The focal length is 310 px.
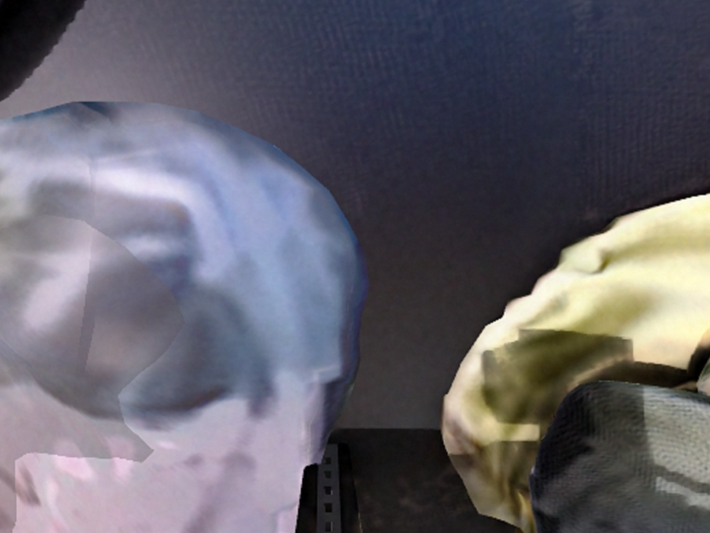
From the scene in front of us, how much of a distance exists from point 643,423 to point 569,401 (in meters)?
0.014

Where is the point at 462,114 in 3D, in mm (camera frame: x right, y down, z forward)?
(25, -38, 73)

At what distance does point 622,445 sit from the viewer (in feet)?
0.271

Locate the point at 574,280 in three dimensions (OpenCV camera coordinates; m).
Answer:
(0.054, 0.002, 0.084)

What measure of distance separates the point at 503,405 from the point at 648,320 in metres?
0.042

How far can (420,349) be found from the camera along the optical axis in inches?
3.70

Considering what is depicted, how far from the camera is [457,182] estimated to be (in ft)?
0.258

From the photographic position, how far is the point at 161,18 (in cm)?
5.8

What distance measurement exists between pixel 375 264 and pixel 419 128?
0.036 meters

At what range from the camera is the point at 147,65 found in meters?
0.061

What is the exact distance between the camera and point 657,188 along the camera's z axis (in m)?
0.085

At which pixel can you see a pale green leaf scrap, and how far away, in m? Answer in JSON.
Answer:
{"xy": [635, 473], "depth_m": 0.084}

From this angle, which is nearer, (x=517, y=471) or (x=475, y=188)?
(x=475, y=188)

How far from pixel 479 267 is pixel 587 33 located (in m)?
0.059

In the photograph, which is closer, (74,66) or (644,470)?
(74,66)

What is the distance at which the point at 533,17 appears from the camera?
2.67 inches

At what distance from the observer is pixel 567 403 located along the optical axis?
0.082m

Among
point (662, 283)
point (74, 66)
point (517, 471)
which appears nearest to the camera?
point (74, 66)
